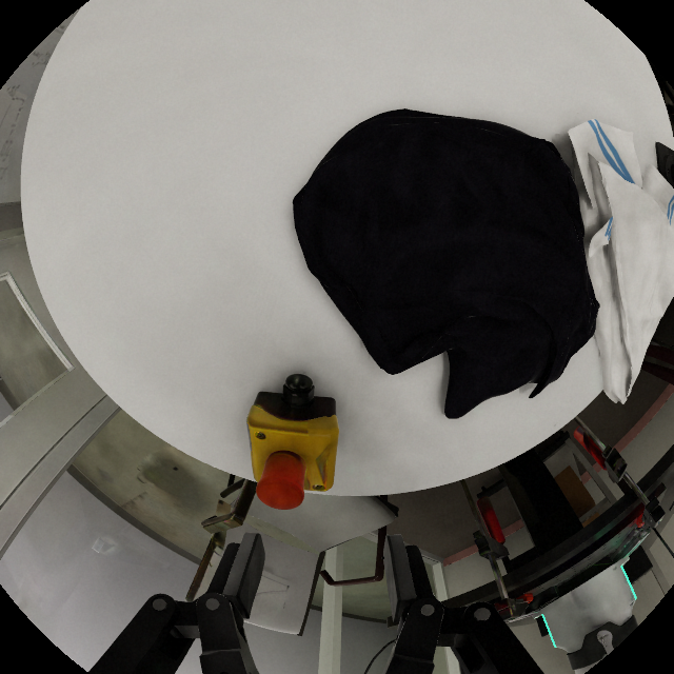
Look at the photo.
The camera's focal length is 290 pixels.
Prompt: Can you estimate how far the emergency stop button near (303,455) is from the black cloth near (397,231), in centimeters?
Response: 18.7

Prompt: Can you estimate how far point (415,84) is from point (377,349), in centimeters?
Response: 22.1

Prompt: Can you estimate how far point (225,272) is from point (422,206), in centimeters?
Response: 16.2

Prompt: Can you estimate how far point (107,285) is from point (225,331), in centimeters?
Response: 14.6

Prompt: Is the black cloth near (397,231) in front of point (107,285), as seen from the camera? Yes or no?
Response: Yes.

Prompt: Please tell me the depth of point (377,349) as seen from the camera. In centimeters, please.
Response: 22.4

